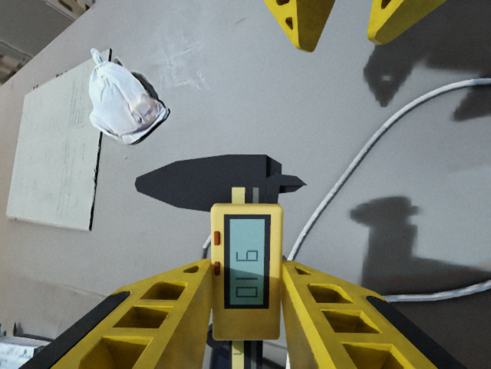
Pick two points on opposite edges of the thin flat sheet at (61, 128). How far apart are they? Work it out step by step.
Physical size ≈ 33.5 cm
Edge pixels: (48, 222), (70, 70)
Size in the image = √((70 - 48)² + (222 - 70)²) = 154 px
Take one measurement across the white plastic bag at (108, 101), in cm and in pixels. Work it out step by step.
Physical size ≈ 10.1 cm
Edge pixels: (90, 120), (134, 76)
Size in the image = √((134 - 90)² + (120 - 76)²) = 62 px
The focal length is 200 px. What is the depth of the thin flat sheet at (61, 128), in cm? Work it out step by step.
Depth = focal length · physical size / size in the image = 200 · 33.5 / 154 = 43.5 cm
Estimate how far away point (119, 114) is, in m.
0.30
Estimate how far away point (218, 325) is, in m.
0.08
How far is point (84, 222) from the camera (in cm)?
35.0
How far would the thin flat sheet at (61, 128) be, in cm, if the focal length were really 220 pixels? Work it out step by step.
Depth = focal length · physical size / size in the image = 220 · 33.5 / 154 = 47.9 cm
